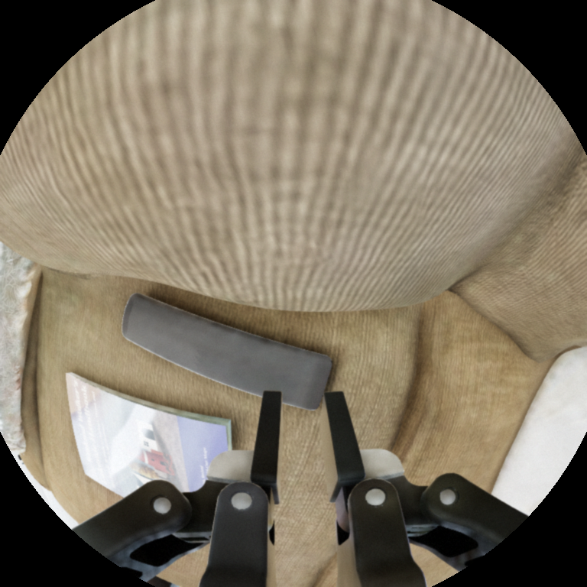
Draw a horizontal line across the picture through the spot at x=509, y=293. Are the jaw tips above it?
No.
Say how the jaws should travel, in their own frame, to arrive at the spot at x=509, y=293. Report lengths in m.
Right: 0.174 m, up: 0.031 m and forward: 0.055 m.
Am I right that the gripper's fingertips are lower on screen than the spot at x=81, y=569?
No.
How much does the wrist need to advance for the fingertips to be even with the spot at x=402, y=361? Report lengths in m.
~0.085 m.
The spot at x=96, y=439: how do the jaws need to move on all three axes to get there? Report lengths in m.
Left: 0.232 m, down: 0.138 m and forward: 0.026 m.
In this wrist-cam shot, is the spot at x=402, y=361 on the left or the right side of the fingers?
Right.
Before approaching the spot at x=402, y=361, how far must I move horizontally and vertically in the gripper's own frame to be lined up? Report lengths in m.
Right: 0.092 m and down: 0.041 m.
